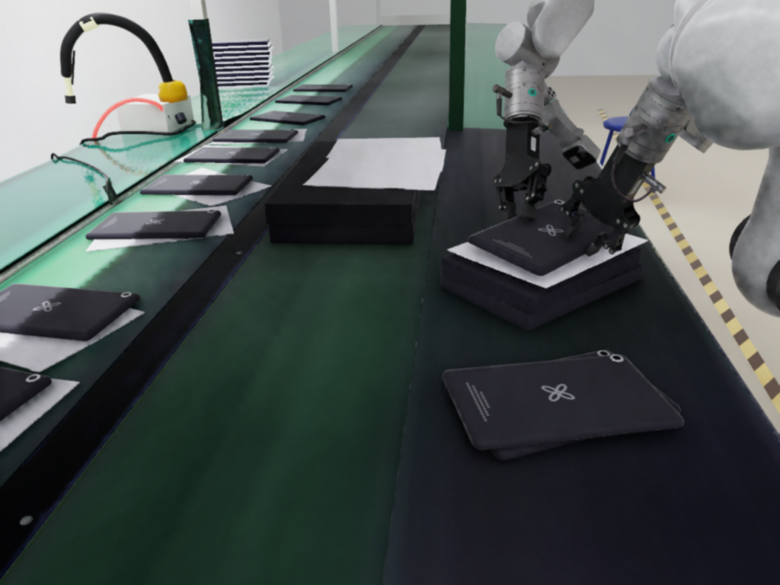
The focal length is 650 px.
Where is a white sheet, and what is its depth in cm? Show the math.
Position in the image: (385, 178)
Opposite edges: (316, 172), (438, 176)
Apparent span = sqrt((438 - 316)**2 + (176 - 172)**2) = 122 px
True span ~ 22.7 cm
Depth = focal length * true span / apparent span = 650 * 22.7 / 122 = 120.9 cm
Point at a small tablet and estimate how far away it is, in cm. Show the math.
Position in the image: (570, 392)
Opposite edges: (457, 410), (658, 391)
Apparent span = sqrt((658 - 457)**2 + (410 - 391)**2) = 202 px
True span ~ 20.7 cm
Depth = focal length * true span / apparent span = 650 * 20.7 / 202 = 66.6 cm
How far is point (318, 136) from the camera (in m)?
1.782
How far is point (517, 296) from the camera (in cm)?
78.9
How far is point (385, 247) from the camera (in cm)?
105.7
